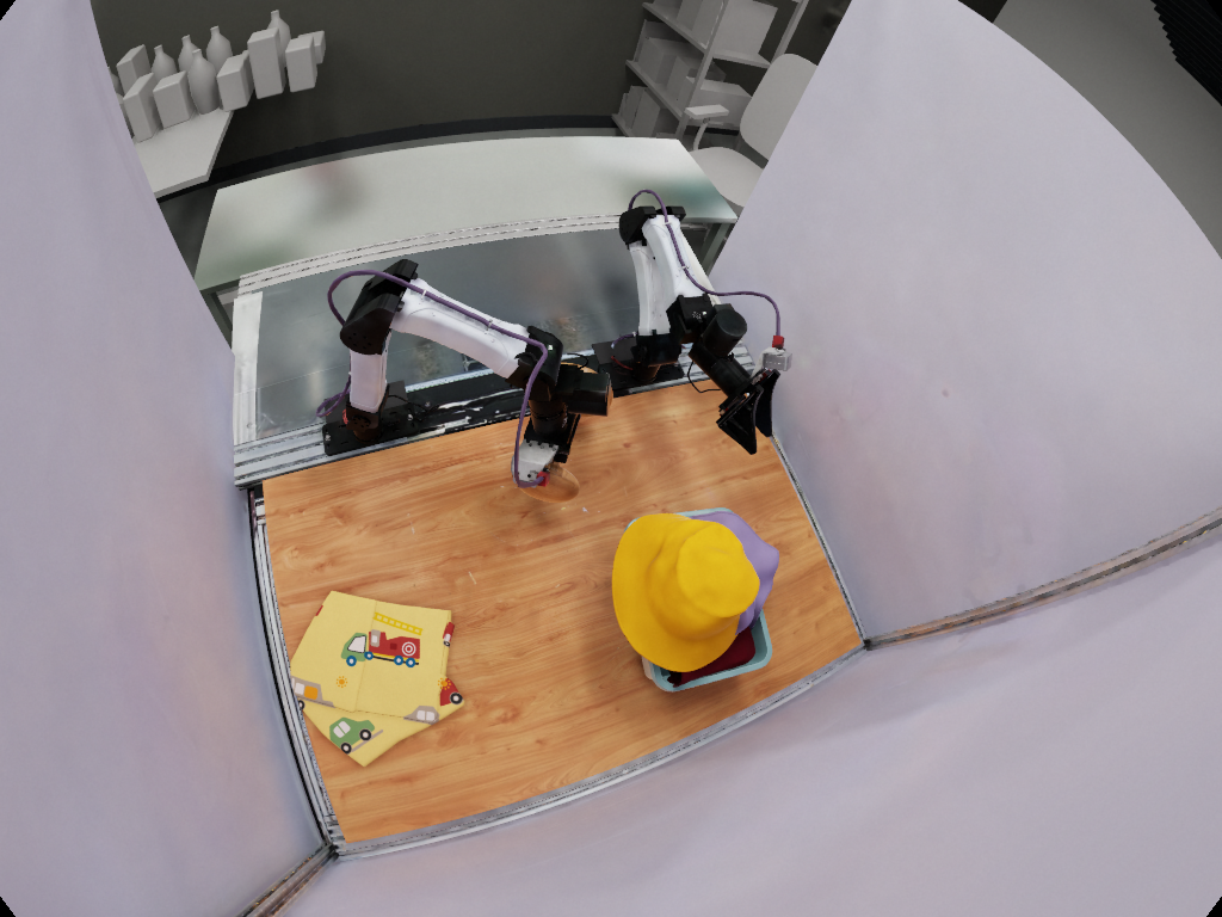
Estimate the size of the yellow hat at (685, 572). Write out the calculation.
Physical span ≈ 22.3 cm
Endpoints: (644, 657), (710, 522)
Span in the image = √((710 − 644)² + (657 − 522)²) = 150 px
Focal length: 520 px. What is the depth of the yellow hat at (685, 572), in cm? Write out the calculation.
Distance from the camera = focal length × physical span ÷ span in the image = 520 × 22.3 ÷ 150 = 77.3 cm
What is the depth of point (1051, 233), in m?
0.507
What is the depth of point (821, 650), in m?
0.974
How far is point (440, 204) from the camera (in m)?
1.336
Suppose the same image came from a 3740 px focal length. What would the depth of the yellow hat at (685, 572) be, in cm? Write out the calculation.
Distance from the camera = focal length × physical span ÷ span in the image = 3740 × 22.3 ÷ 150 = 556.0 cm
